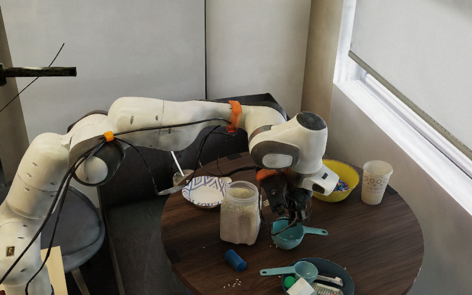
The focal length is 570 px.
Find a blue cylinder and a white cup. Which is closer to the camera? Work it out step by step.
Blue cylinder: pixel (230, 257), depth ≈ 151.2 cm
White cup: pixel (372, 193), depth ≈ 173.4 cm
Compare the depths: 151.2 < 173.4
Answer: blue cylinder
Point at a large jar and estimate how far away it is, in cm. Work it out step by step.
Location: (236, 207)
Opposite edges: (239, 243), (241, 180)
Size in the image = √((241 − 239)² + (243 − 180)²) = 63 px
Actual size ≈ 17.4 cm
Depth = focal length × actual size ÷ size in the image = 570 × 17.4 ÷ 63 = 157.4 cm
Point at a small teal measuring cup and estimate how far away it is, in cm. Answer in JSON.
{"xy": [297, 269], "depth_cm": 145.0}
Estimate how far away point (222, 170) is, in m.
1.892
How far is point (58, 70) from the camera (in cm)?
180.4
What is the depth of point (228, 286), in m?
1.458
